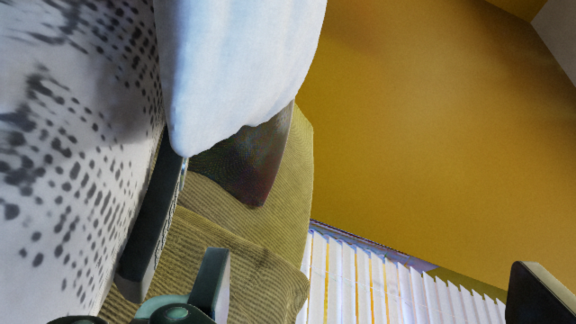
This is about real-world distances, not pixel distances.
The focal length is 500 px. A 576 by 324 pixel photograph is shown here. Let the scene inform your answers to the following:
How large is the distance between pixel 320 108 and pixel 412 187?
1.474ft

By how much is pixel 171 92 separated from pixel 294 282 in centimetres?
51.8

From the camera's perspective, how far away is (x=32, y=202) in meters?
0.200

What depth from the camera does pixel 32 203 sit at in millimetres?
199

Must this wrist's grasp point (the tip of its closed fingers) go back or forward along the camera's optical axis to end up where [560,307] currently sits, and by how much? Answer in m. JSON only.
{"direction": "back", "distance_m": 0.039}

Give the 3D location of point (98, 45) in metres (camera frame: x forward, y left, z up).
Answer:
(0.278, 0.105, 0.065)

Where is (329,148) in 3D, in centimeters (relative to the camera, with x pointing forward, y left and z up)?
(172.7, -14.4, 4.5)

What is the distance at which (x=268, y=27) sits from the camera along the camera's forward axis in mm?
226

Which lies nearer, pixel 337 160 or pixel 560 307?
pixel 560 307

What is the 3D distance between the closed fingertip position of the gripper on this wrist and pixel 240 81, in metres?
0.099

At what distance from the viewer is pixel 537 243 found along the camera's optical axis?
183.4 cm

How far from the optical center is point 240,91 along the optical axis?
0.225 metres

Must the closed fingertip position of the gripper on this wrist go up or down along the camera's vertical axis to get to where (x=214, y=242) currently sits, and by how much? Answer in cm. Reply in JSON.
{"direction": "down", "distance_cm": 6.2}

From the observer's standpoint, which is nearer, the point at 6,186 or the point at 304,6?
the point at 6,186

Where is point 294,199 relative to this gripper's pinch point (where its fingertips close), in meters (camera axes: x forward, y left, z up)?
(0.747, 0.013, -0.034)

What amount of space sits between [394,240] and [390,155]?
0.433 metres

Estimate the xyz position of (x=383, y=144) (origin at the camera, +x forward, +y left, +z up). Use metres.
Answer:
(1.894, -0.362, 0.066)

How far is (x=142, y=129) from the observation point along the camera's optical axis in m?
0.294

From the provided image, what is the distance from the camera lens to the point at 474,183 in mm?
1963

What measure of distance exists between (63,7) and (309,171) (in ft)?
2.518

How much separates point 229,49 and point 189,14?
23mm

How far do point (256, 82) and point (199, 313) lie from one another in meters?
0.143

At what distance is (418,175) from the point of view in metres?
1.835

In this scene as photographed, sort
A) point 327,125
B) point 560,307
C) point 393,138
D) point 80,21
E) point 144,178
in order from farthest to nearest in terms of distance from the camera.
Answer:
1. point 393,138
2. point 327,125
3. point 144,178
4. point 80,21
5. point 560,307

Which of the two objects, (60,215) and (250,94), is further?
(250,94)

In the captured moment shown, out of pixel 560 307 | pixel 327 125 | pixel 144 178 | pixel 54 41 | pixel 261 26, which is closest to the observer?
pixel 560 307

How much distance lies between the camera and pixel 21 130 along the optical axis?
0.210 m
